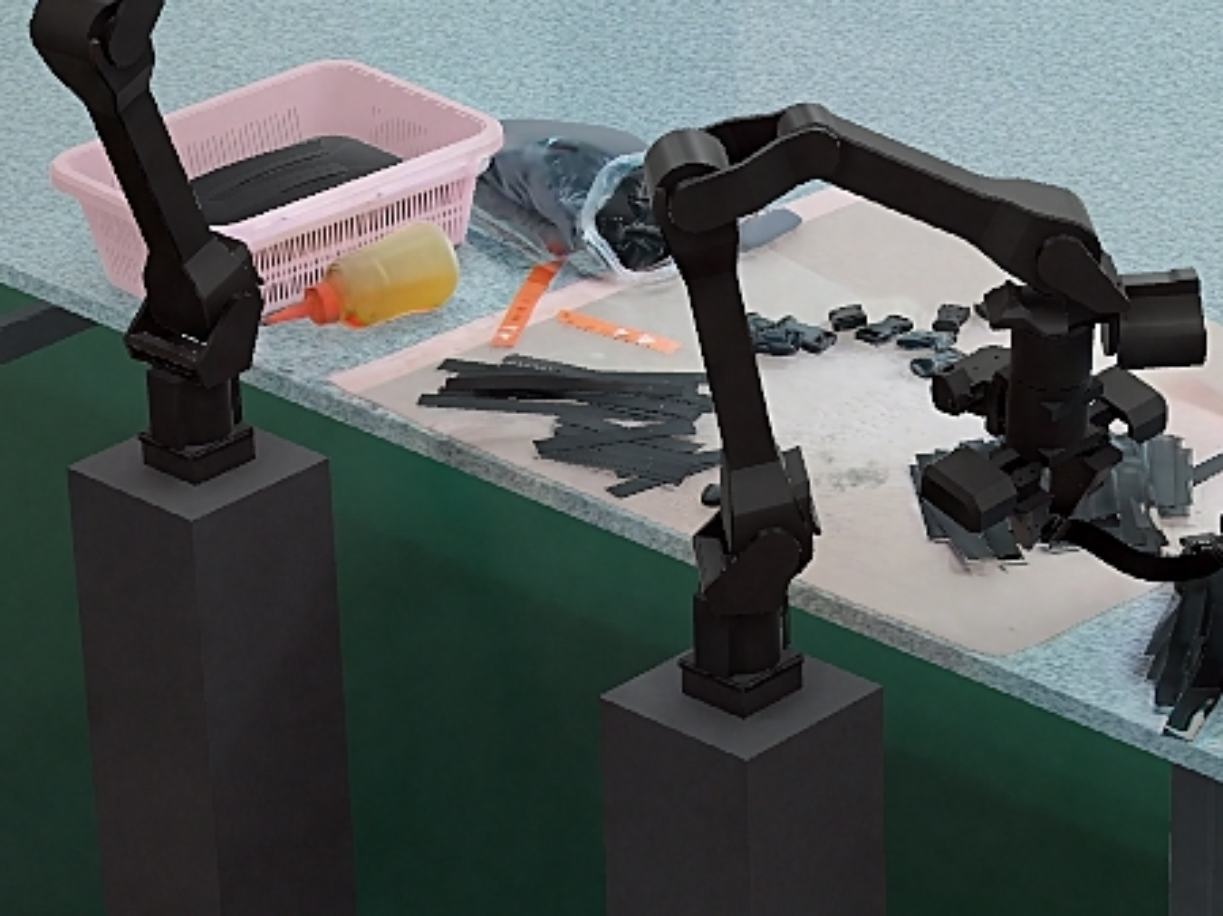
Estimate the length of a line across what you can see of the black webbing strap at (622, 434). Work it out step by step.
True size ~ 12.2 cm
Opposite edges: (535, 446), (692, 426)
Size in the image = sqrt((692 - 535)**2 + (446 - 426)**2) = 158 px
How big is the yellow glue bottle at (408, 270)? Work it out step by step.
True size ~ 10.3 cm
Opposite edges: (337, 298), (456, 253)
Size in the image = sqrt((456 - 337)**2 + (298 - 253)**2) = 127 px
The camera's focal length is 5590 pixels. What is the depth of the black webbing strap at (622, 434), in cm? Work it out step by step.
Depth = focal length * true size / size in the image = 5590 * 12.2 / 158 = 431.6 cm
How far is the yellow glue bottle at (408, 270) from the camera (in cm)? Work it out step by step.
Depth = focal length * true size / size in the image = 5590 * 10.3 / 127 = 453.4 cm
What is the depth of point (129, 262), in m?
4.474
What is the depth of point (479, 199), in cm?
461.1
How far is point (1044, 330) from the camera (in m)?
3.768
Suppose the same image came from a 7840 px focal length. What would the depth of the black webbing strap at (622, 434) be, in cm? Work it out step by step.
Depth = focal length * true size / size in the image = 7840 * 12.2 / 158 = 605.4 cm
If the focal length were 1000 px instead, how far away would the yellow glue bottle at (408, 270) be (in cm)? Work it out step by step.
Depth = focal length * true size / size in the image = 1000 * 10.3 / 127 = 81.1 cm
